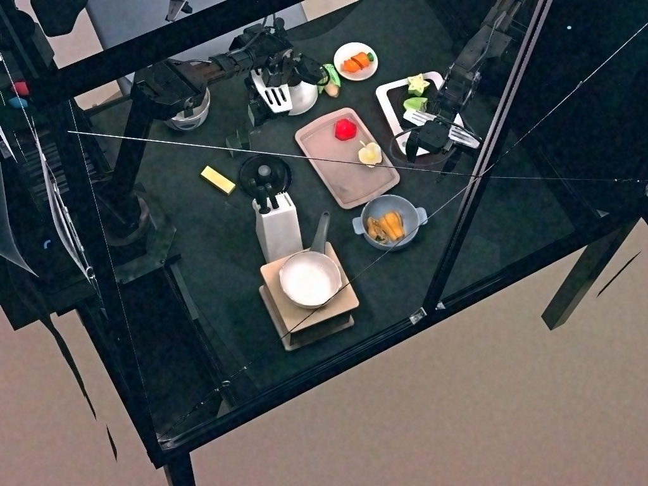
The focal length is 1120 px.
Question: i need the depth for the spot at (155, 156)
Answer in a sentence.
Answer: Its depth is about 2.39 m.

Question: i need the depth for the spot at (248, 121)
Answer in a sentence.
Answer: Its depth is about 2.44 m.

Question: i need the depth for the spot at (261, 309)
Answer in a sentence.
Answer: Its depth is about 2.26 m.

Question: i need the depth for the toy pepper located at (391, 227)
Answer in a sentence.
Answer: Its depth is about 2.33 m.

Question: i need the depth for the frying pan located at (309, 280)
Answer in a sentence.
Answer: Its depth is about 2.17 m.

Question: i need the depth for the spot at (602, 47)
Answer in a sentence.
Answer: Its depth is about 2.44 m.

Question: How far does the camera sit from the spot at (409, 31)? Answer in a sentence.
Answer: I'd say 2.57 m.

